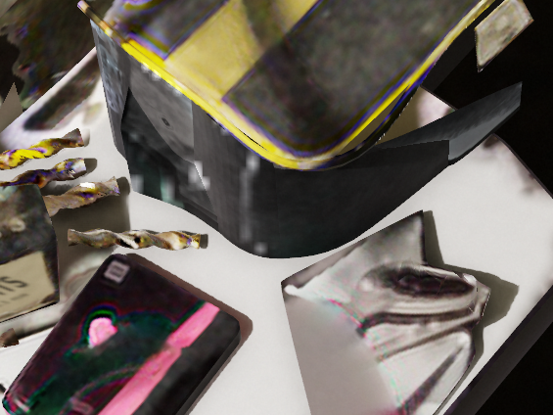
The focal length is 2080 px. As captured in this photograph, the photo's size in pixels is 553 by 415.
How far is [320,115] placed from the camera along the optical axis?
2.649ft

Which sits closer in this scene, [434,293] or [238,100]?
[238,100]

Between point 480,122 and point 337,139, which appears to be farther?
point 480,122

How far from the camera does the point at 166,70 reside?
803mm

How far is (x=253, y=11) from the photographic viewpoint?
2.672 ft

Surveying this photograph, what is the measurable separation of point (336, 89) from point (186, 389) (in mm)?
136

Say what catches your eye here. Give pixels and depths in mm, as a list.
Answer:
- black pink rectangular slab (90,361): 845 mm

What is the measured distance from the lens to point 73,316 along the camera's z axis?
0.856 m

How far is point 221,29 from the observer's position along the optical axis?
0.810 m

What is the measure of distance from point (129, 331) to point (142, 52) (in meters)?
0.120

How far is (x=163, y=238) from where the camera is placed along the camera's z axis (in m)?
0.876

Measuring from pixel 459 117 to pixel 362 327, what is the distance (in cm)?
9.6

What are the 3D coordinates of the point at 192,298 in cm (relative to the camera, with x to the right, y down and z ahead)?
(-3.5, 3.7, 85.7)

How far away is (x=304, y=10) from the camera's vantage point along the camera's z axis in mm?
818

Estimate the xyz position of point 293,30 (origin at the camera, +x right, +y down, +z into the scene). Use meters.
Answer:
(0.007, -0.069, 0.814)

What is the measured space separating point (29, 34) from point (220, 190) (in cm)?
10.0

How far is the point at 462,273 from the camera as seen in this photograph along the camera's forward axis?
85.2 centimetres
